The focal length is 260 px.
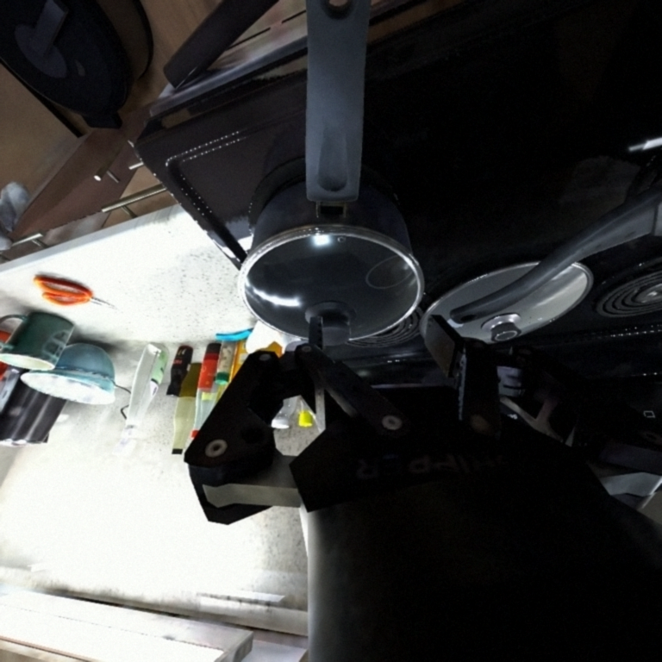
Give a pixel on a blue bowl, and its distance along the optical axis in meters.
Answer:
(93, 359), 0.701 meters

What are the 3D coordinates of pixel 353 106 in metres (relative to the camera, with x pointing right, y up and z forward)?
(0.012, 0.117, 0.138)

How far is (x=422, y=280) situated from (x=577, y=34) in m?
0.19

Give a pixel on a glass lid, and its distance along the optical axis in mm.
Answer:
(351, 300), 258 mm

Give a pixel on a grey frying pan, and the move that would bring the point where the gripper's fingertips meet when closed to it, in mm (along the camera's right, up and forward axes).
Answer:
(614,222), offset (224, 93, 61)

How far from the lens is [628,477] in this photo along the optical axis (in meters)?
0.07

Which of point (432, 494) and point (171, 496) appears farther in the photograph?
point (171, 496)

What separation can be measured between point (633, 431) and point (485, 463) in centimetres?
4.8

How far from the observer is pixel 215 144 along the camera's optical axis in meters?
0.24

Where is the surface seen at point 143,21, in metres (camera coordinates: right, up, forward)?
(-0.543, 0.894, 0.765)

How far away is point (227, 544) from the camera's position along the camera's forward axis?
70.4 centimetres

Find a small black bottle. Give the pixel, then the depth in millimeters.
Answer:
(177, 375), 697 millimeters

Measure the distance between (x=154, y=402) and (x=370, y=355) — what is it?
0.87 m

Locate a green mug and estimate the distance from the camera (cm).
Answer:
(38, 353), 55.9 cm

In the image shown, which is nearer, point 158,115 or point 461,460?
point 461,460

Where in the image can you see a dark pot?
(330, 186)

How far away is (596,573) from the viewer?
3.1 centimetres

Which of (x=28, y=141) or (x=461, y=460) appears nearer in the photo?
(x=461, y=460)

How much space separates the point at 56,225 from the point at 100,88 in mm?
412

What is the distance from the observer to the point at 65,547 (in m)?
0.84

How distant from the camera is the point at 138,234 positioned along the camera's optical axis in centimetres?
39.9

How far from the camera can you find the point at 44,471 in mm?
1013

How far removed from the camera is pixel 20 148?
2.610 feet
